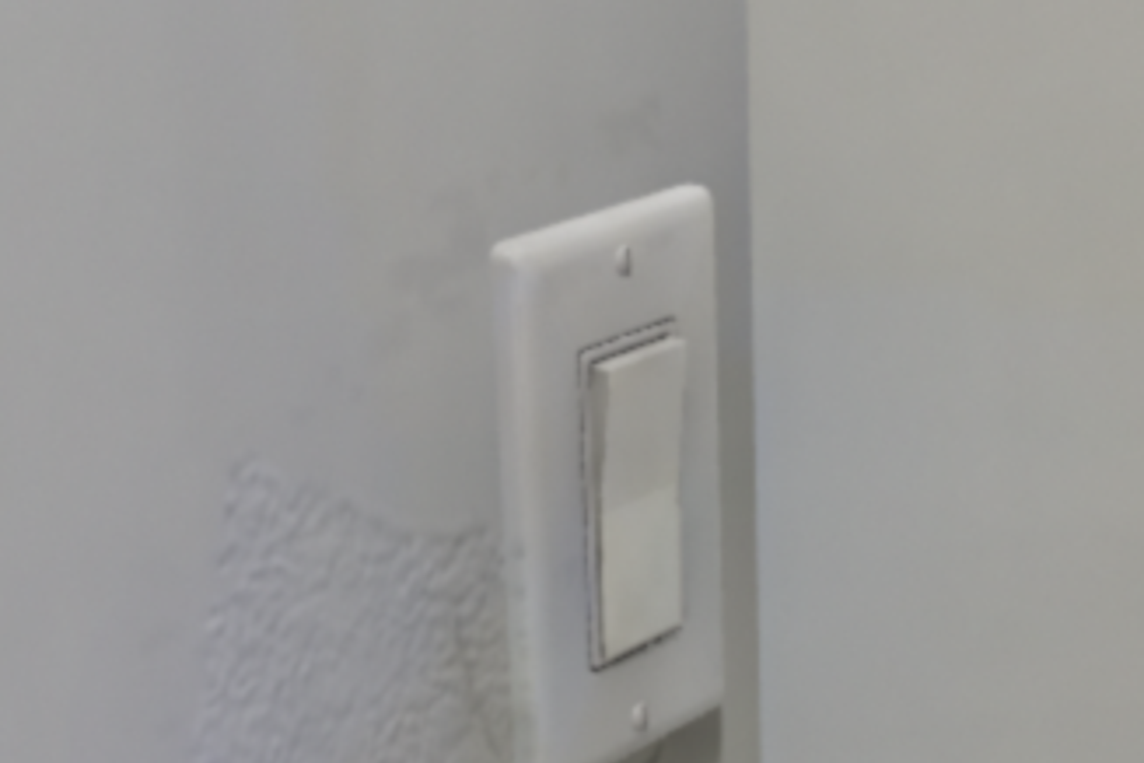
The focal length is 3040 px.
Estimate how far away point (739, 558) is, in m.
0.66
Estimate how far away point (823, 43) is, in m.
0.62
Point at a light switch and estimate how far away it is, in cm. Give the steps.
Location: (652, 572)
Opposite edges: (638, 347), (638, 643)
Apparent size = 643 - 347 = 296 px
Physical size ≈ 6.2 cm
Distance from the camera = focal length × physical size / apparent size = 3040 × 6.2 / 296 = 63.7 cm
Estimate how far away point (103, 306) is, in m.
0.49
